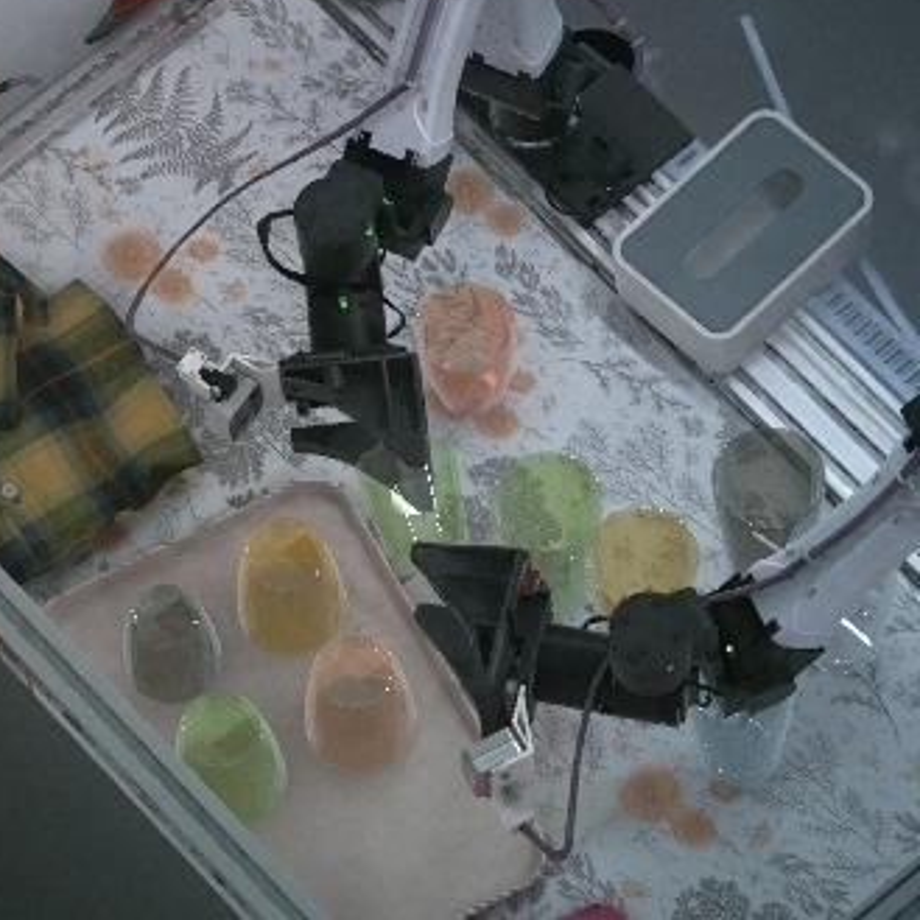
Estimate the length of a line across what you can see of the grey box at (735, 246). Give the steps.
Real size ≈ 19.0 cm
Opposite edges: (653, 323), (833, 156)
Size in the image = √((833 - 653)² + (323 - 156)²) = 246 px
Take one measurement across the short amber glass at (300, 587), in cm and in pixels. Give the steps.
Real size ≈ 8.1 cm
Opposite edges: (237, 587), (343, 587)
Size in the image = 343 - 237 = 106 px
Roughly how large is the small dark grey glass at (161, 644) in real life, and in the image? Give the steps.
Real size ≈ 7.6 cm
Opposite edges: (123, 644), (220, 644)
Size in the image = 220 - 123 = 97 px
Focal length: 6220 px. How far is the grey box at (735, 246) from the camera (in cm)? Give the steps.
Distance = focal length × real size / size in the image = 6220 × 19.0 / 246 = 480.4 cm
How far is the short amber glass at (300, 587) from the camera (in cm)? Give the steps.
Distance = focal length × real size / size in the image = 6220 × 8.1 / 106 = 475.3 cm
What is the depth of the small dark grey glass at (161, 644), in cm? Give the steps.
Distance = focal length × real size / size in the image = 6220 × 7.6 / 97 = 487.3 cm
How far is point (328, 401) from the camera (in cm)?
448.1
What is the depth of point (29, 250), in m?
4.903
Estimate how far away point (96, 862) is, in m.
3.879
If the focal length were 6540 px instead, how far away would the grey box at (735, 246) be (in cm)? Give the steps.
Distance = focal length × real size / size in the image = 6540 × 19.0 / 246 = 505.1 cm
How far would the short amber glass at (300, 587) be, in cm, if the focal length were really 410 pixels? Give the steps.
Distance = focal length × real size / size in the image = 410 × 8.1 / 106 = 31.3 cm
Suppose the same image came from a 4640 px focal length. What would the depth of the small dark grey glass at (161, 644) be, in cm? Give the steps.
Distance = focal length × real size / size in the image = 4640 × 7.6 / 97 = 363.5 cm
